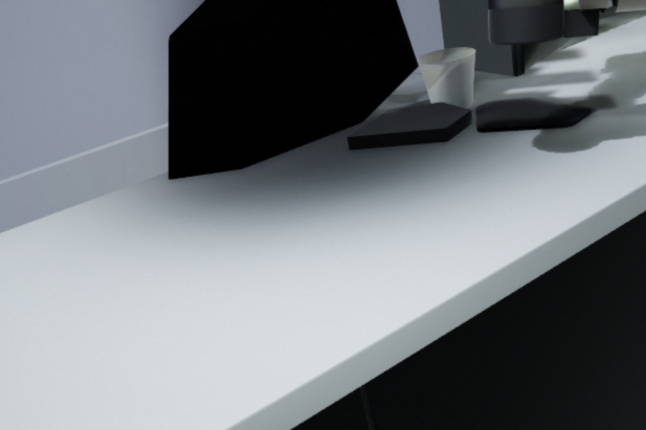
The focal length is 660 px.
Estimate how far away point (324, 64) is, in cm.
97.5
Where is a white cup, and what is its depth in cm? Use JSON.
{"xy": [447, 78], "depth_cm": 98.1}
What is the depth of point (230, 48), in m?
0.894
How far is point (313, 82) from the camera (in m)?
0.972
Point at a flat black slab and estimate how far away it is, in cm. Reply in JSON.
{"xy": [527, 109], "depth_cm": 94.3}
